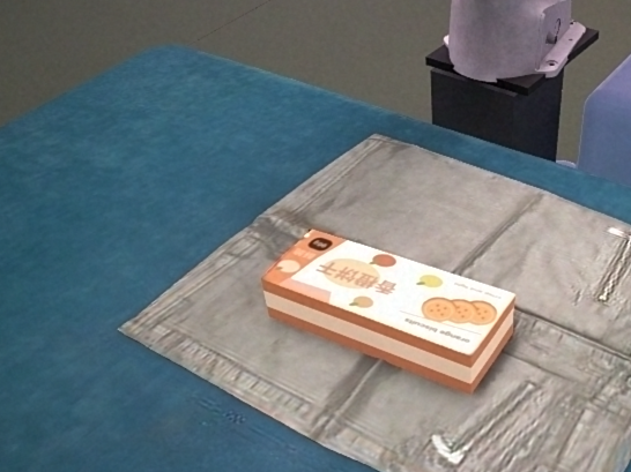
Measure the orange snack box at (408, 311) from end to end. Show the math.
Actual size ≈ 23.2 cm
Endpoints: (277, 261), (502, 348)
Size in the image = √((502 − 277)² + (348 − 261)²) = 241 px
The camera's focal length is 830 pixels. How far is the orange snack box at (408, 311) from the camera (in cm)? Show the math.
Depth = focal length × actual size / size in the image = 830 × 23.2 / 241 = 79.9 cm
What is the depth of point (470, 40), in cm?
112.8
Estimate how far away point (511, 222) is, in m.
0.915
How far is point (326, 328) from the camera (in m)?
0.788
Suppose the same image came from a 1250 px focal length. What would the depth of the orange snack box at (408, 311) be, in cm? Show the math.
Depth = focal length × actual size / size in the image = 1250 × 23.2 / 241 = 120.3 cm
